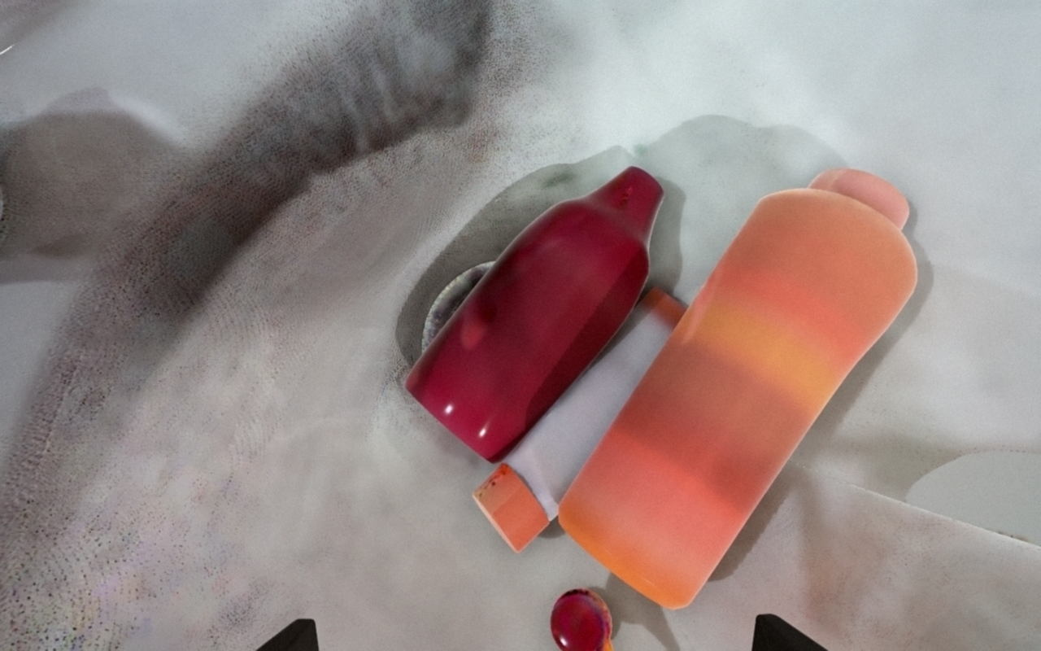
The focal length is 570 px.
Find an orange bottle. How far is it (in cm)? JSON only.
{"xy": [850, 243], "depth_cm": 23.9}
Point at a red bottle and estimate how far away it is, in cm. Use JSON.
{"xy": [540, 305], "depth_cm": 29.6}
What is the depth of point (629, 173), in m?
0.325
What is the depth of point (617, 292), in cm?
31.0
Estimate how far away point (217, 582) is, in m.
0.260
